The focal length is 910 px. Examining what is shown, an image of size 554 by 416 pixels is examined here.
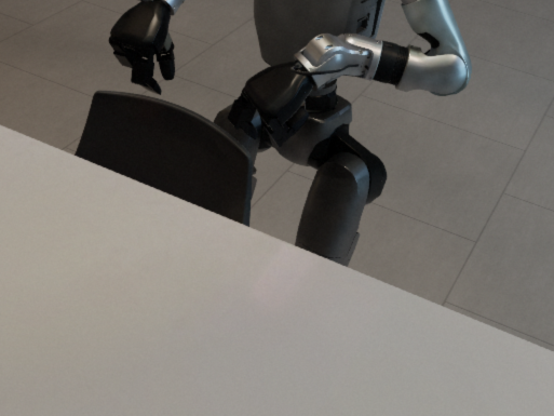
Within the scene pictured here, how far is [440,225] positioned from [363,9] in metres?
1.345

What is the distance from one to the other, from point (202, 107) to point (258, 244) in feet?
6.611

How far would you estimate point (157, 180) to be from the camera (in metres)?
1.437

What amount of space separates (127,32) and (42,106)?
1.580 m

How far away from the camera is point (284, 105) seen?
127.1cm

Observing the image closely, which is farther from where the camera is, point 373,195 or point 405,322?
point 373,195

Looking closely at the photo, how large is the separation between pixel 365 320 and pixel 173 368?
0.705 feet

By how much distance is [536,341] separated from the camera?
2275 millimetres

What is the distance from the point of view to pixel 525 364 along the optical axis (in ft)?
3.069

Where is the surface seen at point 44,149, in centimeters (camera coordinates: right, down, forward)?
(-29.3, -7.3, 113.9)

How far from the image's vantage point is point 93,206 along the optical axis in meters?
1.056

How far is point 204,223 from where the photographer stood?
3.471 feet

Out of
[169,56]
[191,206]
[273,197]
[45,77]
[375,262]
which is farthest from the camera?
[45,77]

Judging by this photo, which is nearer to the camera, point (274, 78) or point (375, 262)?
point (274, 78)

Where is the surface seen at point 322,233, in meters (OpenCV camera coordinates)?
(0.075, 0.043, 1.516)

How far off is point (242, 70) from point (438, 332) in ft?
7.864

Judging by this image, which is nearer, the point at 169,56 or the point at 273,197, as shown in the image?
the point at 169,56

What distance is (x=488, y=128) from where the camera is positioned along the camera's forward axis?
10.295ft

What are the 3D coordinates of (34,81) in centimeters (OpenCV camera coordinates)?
(-81.0, -42.1, 300.4)

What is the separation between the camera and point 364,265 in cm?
243.5

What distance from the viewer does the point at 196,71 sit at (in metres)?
3.203

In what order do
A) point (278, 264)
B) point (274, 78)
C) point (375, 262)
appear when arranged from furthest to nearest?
point (375, 262)
point (274, 78)
point (278, 264)

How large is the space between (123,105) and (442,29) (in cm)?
49.9
